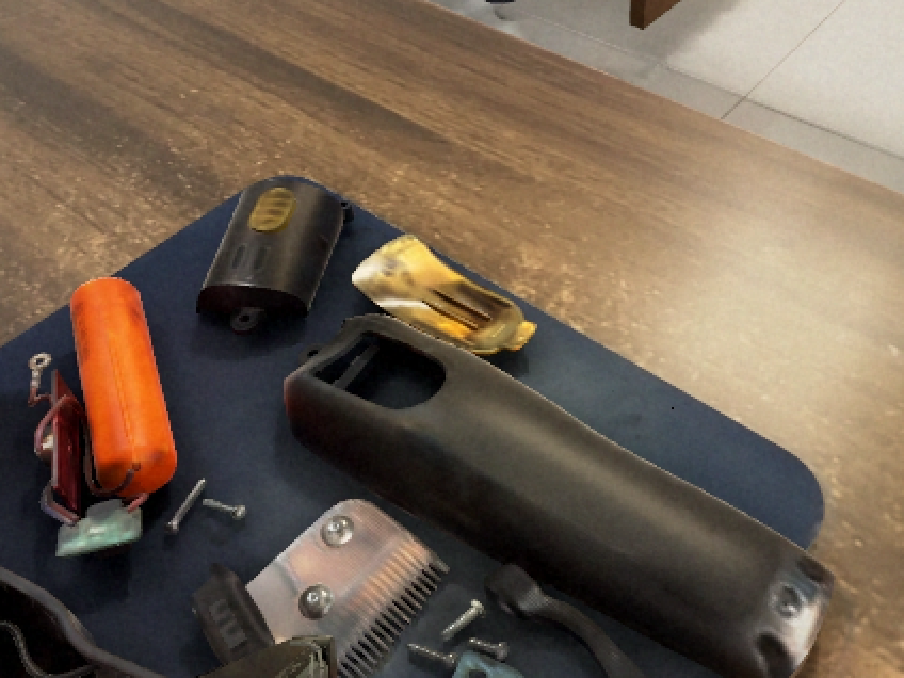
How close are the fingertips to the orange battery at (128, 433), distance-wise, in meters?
The straight-line distance between the gripper tips and the orange battery at (128, 433) is 0.187 m.

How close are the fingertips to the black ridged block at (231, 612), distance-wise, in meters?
The straight-line distance between the gripper tips and the black ridged block at (231, 612) is 0.155 m.

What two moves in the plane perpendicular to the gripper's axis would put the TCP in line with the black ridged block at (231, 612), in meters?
To line the gripper up with the black ridged block at (231, 612) in its own frame, it should move 0.079 m left and 0.072 m down.

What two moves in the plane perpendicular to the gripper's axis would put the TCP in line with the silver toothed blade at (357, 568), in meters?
In the gripper frame, pointing the fingers straight at the silver toothed blade at (357, 568) calls for a shift of 0.054 m left and 0.071 m down.

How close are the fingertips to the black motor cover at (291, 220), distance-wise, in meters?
The straight-line distance between the gripper tips and the black motor cover at (291, 220) is 0.229 m.

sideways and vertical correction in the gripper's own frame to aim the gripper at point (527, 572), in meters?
To line the gripper up with point (527, 572) in its own frame, it should move 0.014 m left and 0.071 m down.

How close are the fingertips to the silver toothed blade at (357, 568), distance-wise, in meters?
The straight-line distance between the gripper tips and the silver toothed blade at (357, 568) is 0.156 m.

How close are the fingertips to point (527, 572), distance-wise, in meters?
The straight-line distance between the gripper tips and point (527, 572) is 0.145 m.

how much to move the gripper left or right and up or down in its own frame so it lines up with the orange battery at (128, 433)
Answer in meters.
To center the orange battery at (128, 433) on the tool axis, the gripper moves 0.113 m left and 0.043 m down.

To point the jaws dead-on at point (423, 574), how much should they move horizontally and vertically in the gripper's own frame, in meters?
The in-plane displacement from the gripper axis to point (423, 574) amounts to 0.038 m left and 0.071 m down.

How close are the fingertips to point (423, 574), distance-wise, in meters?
The straight-line distance between the gripper tips and point (423, 574) is 0.150 m.

